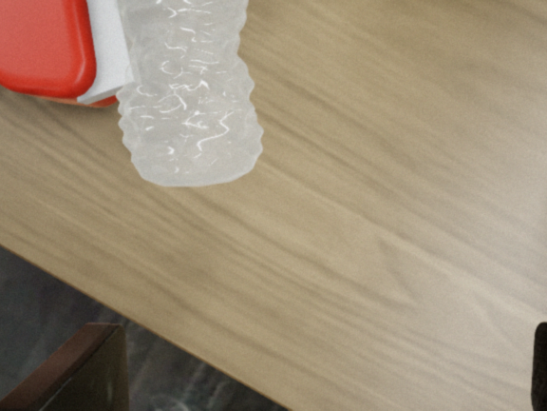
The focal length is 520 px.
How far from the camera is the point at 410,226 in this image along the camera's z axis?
0.275m

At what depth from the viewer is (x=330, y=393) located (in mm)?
286

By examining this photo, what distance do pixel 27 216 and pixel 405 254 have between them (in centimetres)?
20.8

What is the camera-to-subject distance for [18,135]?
28.8 cm

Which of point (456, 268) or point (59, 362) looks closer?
point (59, 362)

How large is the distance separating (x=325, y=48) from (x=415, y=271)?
12.7 centimetres

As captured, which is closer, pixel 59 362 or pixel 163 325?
pixel 59 362

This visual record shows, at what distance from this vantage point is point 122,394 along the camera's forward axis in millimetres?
105

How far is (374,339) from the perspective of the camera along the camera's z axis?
0.281 meters

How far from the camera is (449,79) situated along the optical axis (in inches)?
10.51

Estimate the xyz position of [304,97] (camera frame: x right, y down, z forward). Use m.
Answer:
(0.016, -0.057, 0.274)

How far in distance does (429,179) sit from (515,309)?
8.4cm

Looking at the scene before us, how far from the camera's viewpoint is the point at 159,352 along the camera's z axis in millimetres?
1011

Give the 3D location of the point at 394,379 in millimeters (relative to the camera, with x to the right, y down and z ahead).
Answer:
(66, 95, 282)

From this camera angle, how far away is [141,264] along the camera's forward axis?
0.289 metres

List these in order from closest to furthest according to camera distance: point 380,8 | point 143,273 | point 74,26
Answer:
point 74,26
point 380,8
point 143,273

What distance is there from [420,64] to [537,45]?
0.196ft
